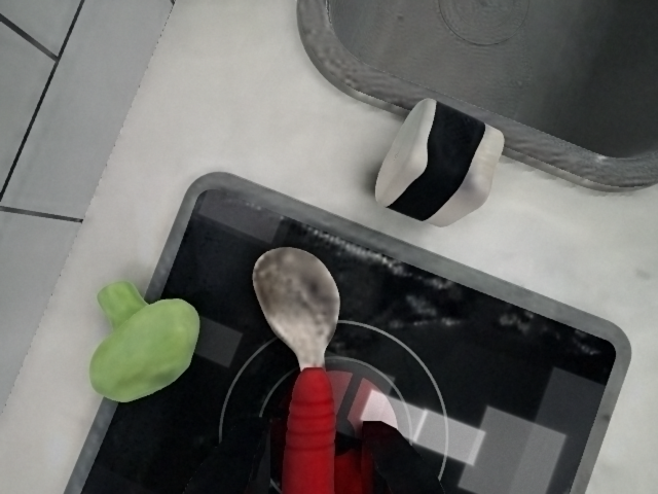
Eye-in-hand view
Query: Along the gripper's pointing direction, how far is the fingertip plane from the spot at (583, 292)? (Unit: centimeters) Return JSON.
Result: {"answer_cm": 0.6}
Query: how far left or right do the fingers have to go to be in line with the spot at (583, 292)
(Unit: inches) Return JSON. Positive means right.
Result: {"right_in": 4.4}
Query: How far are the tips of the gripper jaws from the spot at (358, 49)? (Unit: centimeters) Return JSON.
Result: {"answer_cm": 21.5}
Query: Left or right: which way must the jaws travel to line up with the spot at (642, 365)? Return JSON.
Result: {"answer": "right"}
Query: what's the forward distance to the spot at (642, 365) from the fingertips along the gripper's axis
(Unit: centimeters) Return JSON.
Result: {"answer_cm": 0.6}
